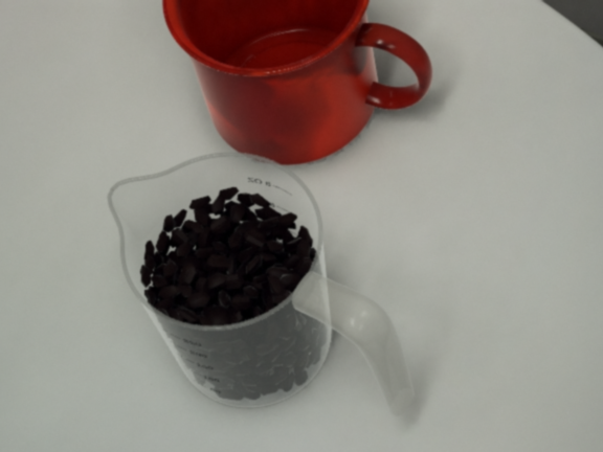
1. From the camera's point of view, is the spot at pixel 252,298 more than 60 centimetres away?
a: No b: Yes
b: Yes
2. Can you tell how far the spot at pixel 12,331 is from the camera?
a: 128.3 centimetres b: 188.2 centimetres c: 87.5 centimetres d: 276.0 centimetres
c: 87.5 centimetres
3. Estimate the real-world distance between the spot at pixel 12,331 and the spot at pixel 528,421.
a: 23.0 centimetres b: 12.0 centimetres c: 44.3 centimetres
a: 23.0 centimetres
4. Estimate depth: the spot at pixel 94,197.
a: 90.6 centimetres b: 44.7 centimetres
a: 90.6 centimetres
